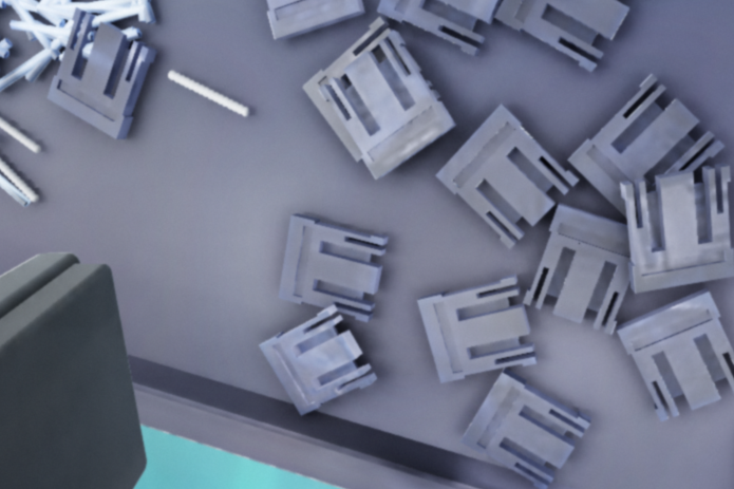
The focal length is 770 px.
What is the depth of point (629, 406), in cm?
15.7
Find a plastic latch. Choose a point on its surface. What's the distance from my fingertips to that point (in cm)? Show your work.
Where the fingertips would meet: at (441, 366), depth ≈ 7.4 cm
Plastic latch: at (394, 133), depth ≈ 14.8 cm
Ahead = object depth − fingertip depth = 14.8 − 7.4 = 7.4 cm
Right of the fingertips ≈ -0.6 cm
Down from the fingertips ≈ -4.2 cm
Distance = √(ahead² + right² + down²) = √(7.4² + (-0.6)² + (-4.2)²) = 8.5 cm
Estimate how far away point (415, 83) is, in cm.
14.4
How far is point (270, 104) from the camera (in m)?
0.160
